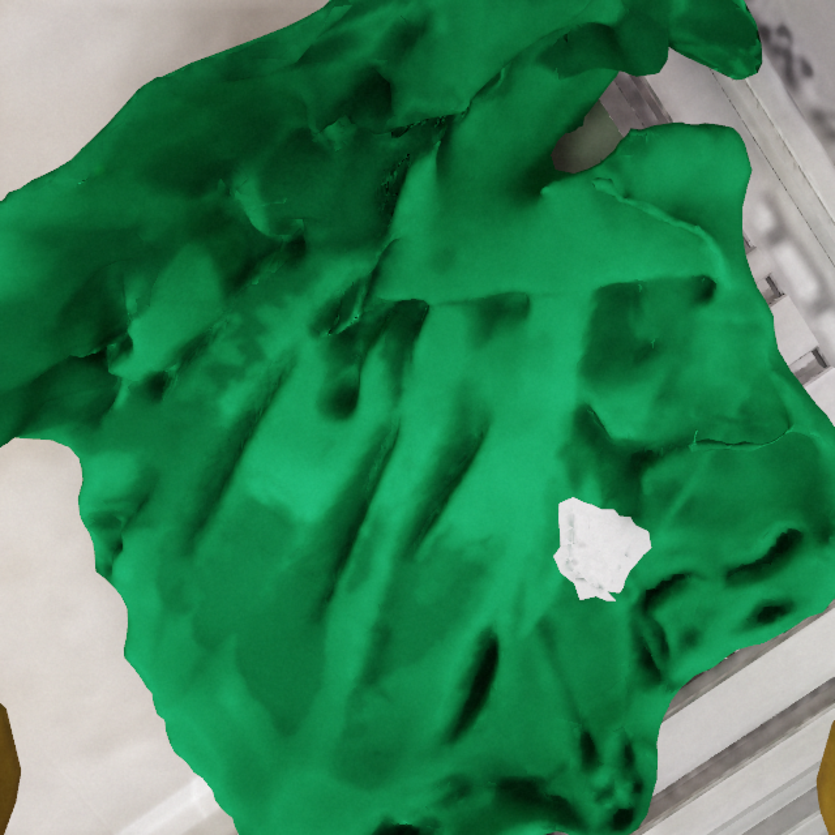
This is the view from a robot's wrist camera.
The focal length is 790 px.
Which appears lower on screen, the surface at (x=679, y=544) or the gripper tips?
the gripper tips
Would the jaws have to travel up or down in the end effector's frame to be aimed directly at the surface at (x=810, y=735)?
down
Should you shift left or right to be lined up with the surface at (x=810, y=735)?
right
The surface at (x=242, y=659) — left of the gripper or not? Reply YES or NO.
YES
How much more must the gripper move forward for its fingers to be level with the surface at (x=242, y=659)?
about 11.0 centimetres
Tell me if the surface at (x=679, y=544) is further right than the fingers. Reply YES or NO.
YES
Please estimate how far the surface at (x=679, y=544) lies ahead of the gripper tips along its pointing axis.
about 12.1 centimetres
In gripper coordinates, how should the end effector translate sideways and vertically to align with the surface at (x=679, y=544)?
7.3 centimetres to the right; 5.1 centimetres down
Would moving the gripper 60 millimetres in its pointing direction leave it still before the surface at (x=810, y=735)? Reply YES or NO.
YES
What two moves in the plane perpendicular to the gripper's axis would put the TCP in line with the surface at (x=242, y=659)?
5.0 centimetres to the left; 8.1 centimetres down
